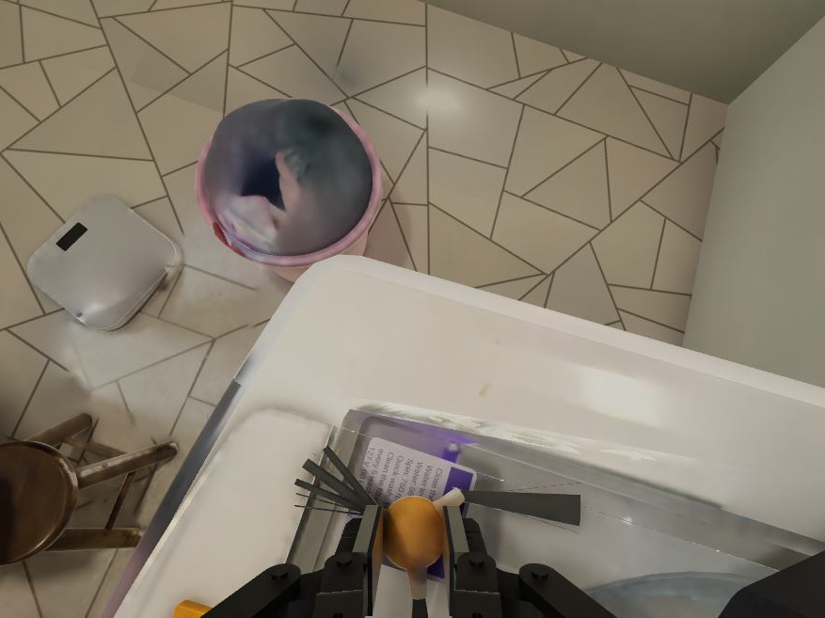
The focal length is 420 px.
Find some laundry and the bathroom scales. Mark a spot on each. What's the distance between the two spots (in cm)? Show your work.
Laundry: pixel (279, 194), depth ≈ 79.1 cm
Bathroom scales: pixel (116, 261), depth ≈ 109.5 cm
Offset in the image plane ≈ 53.5 cm
Depth offset = 109.5 - 79.1 = 30.4 cm
Straight-line distance = sqrt(offset in the image plane^2 + depth offset^2) = sqrt(53.5^2 + 30.4^2) = 61.5 cm
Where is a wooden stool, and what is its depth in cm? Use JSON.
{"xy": [21, 491], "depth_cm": 77.3}
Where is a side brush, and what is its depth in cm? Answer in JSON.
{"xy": [402, 546], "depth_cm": 17.0}
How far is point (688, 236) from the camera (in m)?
1.26
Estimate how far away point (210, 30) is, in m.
1.28
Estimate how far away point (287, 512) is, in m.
0.20
